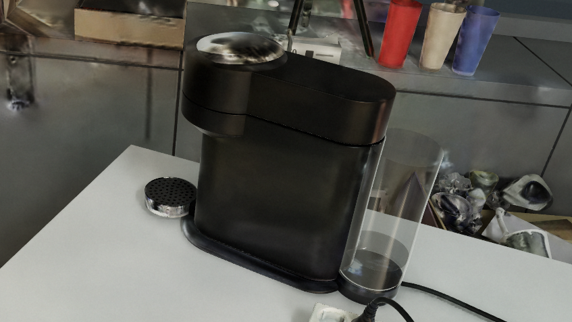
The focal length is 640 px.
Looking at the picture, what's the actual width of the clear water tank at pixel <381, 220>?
For the clear water tank at pixel <381, 220>, the width is 88 millimetres.

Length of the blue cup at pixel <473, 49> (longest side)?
Based on the photo, the length of the blue cup at pixel <473, 49> is estimated at 169 millimetres.

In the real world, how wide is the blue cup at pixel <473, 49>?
The span of the blue cup at pixel <473, 49> from edge to edge is 69 millimetres.

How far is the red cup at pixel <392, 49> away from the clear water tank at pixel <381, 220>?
A string stretched from the red cup at pixel <392, 49> to the clear water tank at pixel <381, 220> would measure 832 millimetres.

